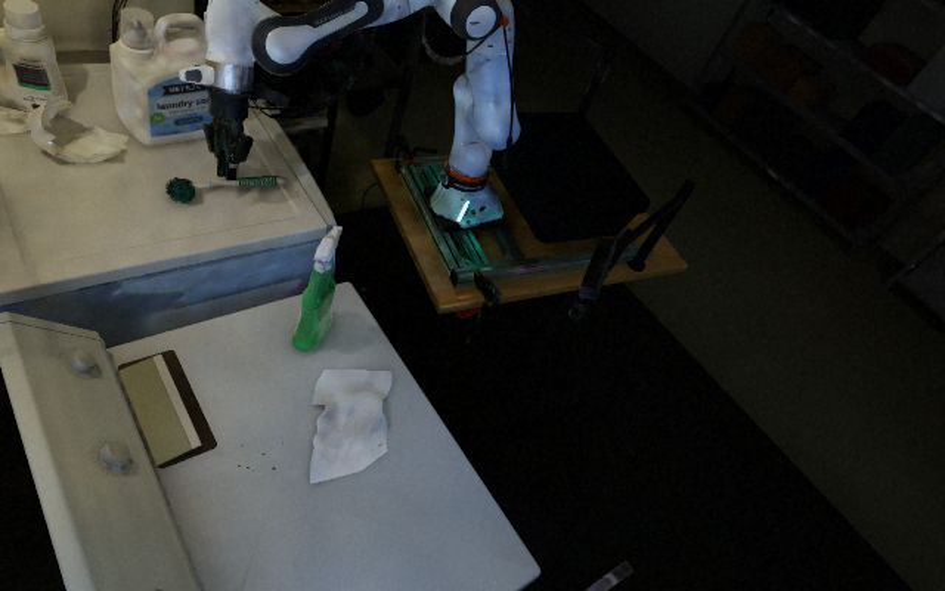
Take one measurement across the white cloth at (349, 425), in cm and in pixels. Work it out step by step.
True span ≈ 12.9 cm
Endpoints: (317, 425), (386, 427)
Apparent span = √((386 - 317)² + (427 - 425)²) = 69 px
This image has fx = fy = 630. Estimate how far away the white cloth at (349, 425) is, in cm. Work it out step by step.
Depth = focal length × true span / apparent span = 630 × 12.9 / 69 = 117.8 cm
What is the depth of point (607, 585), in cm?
101.0
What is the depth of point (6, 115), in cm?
132.8
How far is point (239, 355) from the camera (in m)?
1.218
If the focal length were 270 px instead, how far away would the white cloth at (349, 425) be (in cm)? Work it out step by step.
Depth = focal length × true span / apparent span = 270 × 12.9 / 69 = 50.5 cm
